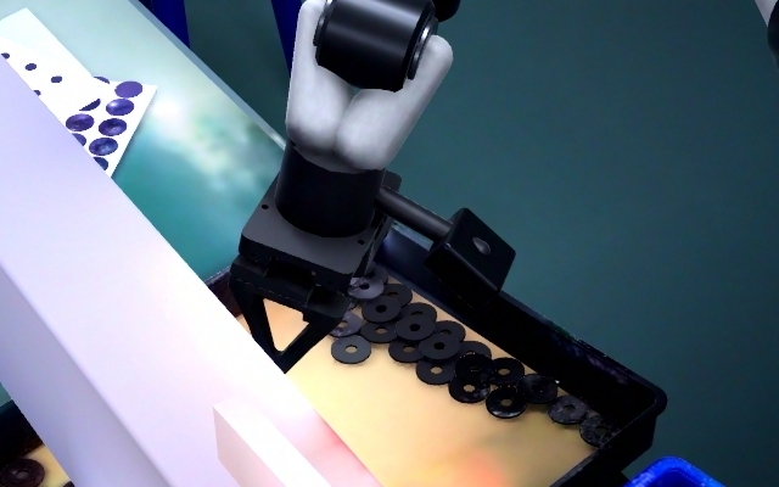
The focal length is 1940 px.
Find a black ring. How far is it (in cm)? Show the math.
Position in the image: (573, 418)
Edge pixels: (547, 409), (590, 409)
Size in pixels = 590 - 547 = 43 px
Physical size ≈ 2.9 cm
Distance = focal length × physical size / size in pixels = 1940 × 2.9 / 43 = 130.8 cm
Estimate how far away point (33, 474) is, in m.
1.30
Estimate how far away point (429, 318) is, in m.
1.40
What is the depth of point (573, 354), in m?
1.34
